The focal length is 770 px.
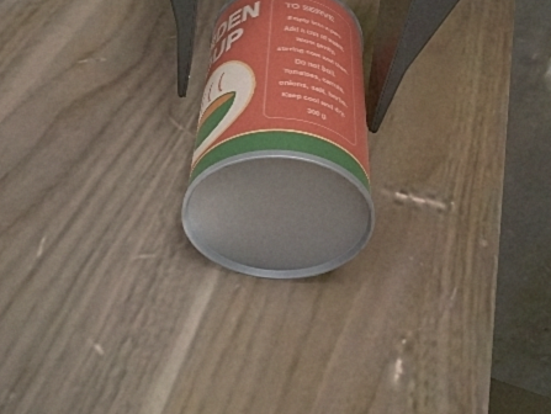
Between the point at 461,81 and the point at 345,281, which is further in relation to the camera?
the point at 461,81

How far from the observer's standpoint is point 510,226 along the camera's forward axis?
107.1cm

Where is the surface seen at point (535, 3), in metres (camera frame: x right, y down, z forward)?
(0.290, -0.227, 0.827)

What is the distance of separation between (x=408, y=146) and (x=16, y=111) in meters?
0.17

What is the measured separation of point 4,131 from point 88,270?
0.250ft

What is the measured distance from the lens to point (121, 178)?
31.1 cm

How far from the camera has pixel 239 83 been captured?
273mm

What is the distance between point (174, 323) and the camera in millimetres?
274

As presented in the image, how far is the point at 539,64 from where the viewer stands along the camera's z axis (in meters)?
0.88

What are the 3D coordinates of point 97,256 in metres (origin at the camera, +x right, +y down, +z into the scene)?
(-0.065, 0.018, 0.285)

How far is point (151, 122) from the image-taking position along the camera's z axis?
1.096ft

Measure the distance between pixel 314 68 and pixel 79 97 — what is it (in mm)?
116

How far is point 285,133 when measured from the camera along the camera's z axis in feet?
0.82

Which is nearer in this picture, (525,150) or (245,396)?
(245,396)

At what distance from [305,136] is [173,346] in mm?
85

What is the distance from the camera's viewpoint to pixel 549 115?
925mm
